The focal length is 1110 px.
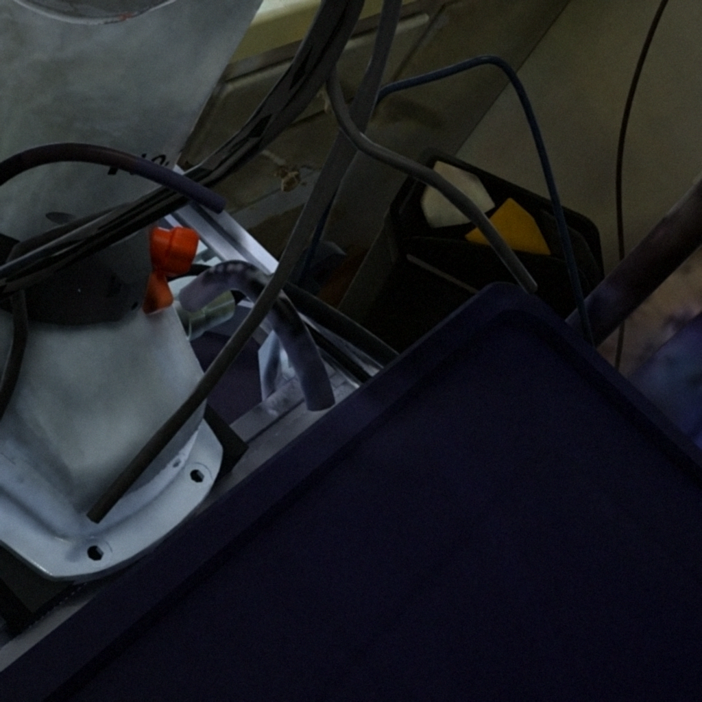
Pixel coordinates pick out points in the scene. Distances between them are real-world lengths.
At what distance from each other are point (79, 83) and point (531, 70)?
176.9 cm

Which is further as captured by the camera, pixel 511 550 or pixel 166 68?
pixel 511 550

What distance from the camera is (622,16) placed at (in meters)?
1.96

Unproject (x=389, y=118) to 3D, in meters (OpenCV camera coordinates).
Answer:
(0.058, -0.348, 1.661)

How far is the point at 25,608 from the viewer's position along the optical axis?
53.5 cm

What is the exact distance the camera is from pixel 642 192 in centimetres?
206.9

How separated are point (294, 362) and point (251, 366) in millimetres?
218

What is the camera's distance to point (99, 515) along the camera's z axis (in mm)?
535

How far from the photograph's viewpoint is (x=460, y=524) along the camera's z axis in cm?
55.3

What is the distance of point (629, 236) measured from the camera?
211.9cm

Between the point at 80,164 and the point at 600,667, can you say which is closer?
the point at 80,164

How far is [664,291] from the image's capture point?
1.45m

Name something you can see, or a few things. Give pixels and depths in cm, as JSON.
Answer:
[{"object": "dark blue cord", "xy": [554, 197], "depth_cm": 68.1}]

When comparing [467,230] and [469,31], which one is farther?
[467,230]

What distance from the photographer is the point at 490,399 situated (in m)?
0.62

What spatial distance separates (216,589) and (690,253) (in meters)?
0.52

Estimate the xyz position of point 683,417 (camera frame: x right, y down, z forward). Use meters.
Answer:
(0.458, 0.091, 1.533)

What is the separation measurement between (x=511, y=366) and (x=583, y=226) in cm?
131.7
